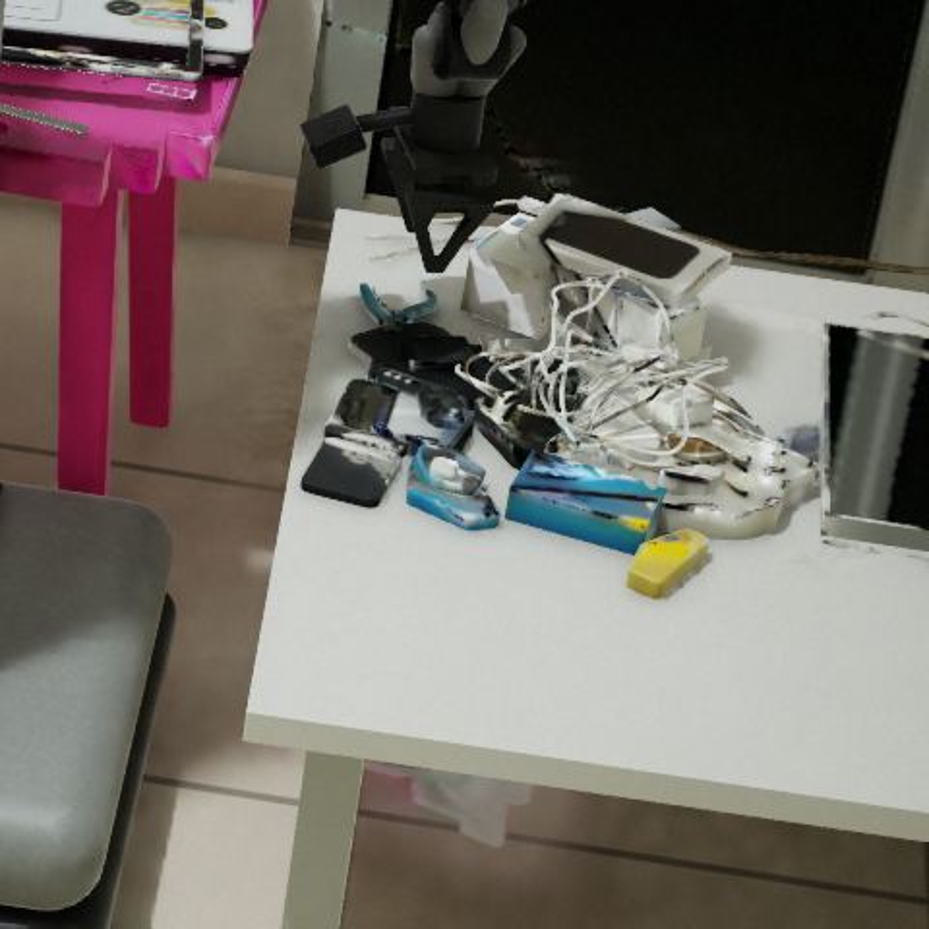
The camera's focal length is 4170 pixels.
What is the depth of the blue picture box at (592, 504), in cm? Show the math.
Actual span ≈ 11.1 cm
Endpoints: (513, 482), (657, 523)
Apparent span = √((657 − 513)² + (523 − 482)²) = 150 px
Depth = focal length × actual span ÷ apparent span = 4170 × 11.1 ÷ 150 = 308.6 cm
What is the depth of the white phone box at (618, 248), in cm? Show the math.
Actual span ≈ 14.9 cm
Endpoints: (536, 218), (710, 283)
Apparent span = √((710 − 536)² + (283 − 218)²) = 186 px
Depth = focal length × actual span ÷ apparent span = 4170 × 14.9 ÷ 186 = 334.0 cm
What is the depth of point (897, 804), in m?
2.837
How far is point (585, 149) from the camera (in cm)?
402.0
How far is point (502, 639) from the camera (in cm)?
295.5
